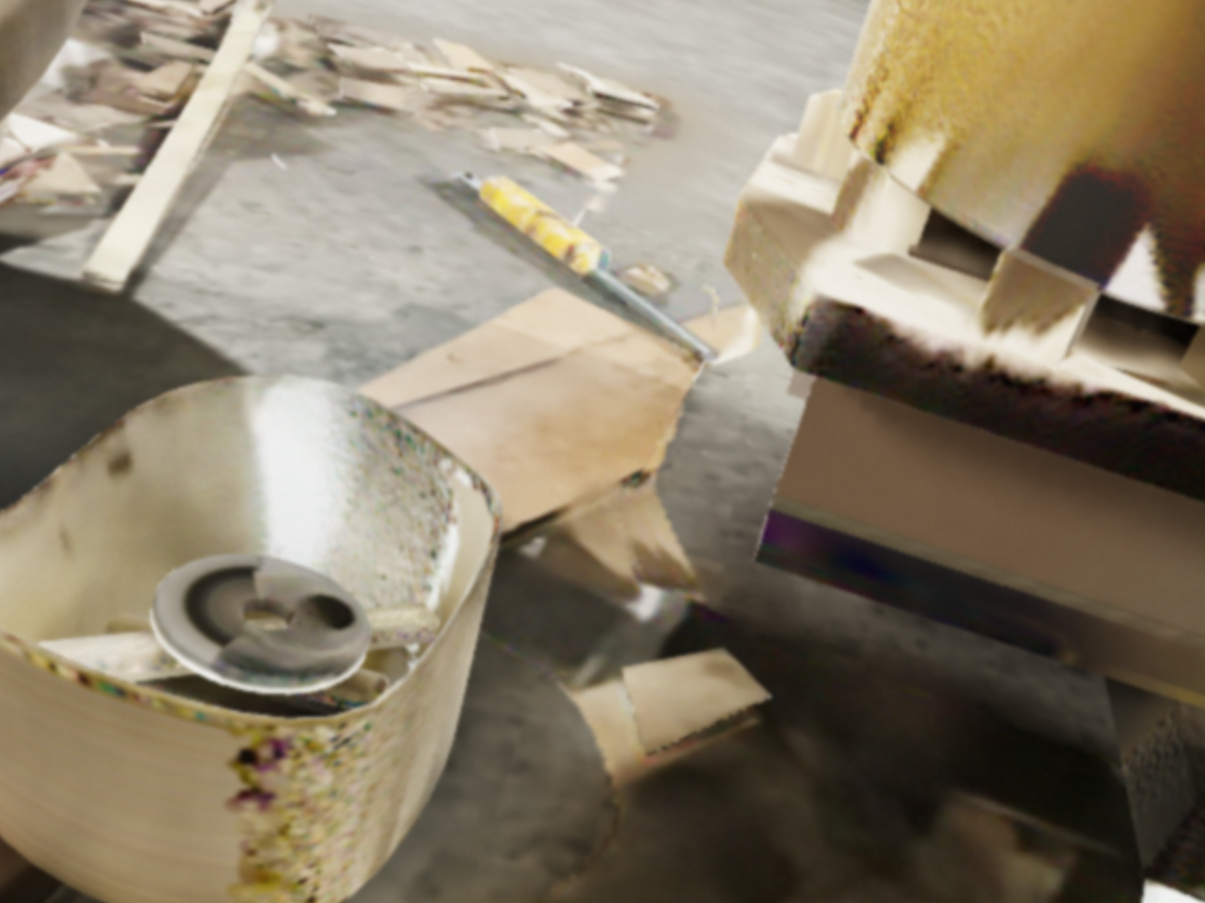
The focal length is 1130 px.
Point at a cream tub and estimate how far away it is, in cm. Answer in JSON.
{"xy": [263, 804], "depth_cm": 23.3}
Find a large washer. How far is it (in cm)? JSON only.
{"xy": [271, 662], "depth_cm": 26.9}
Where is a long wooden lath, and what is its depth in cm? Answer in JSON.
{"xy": [136, 227], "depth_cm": 53.2}
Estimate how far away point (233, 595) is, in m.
0.28
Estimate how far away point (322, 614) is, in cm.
29.2
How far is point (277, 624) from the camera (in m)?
0.29
